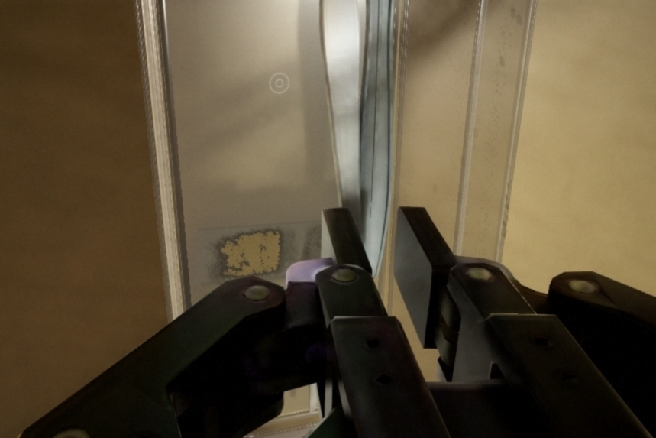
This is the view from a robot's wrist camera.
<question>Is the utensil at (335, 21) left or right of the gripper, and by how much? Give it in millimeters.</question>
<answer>About 10 mm to the left, I think.</answer>
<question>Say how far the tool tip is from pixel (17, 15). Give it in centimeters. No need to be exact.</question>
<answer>Pixel (17, 15) is 11 cm away.</answer>
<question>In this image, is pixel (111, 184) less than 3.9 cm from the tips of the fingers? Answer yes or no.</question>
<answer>no</answer>
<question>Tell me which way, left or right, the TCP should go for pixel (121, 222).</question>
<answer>It's left for pixel (121, 222).</answer>
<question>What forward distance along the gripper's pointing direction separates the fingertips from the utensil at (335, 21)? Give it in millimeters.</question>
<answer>About 14 mm.</answer>
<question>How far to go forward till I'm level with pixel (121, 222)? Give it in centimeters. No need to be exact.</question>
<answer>Roughly 1 cm.</answer>
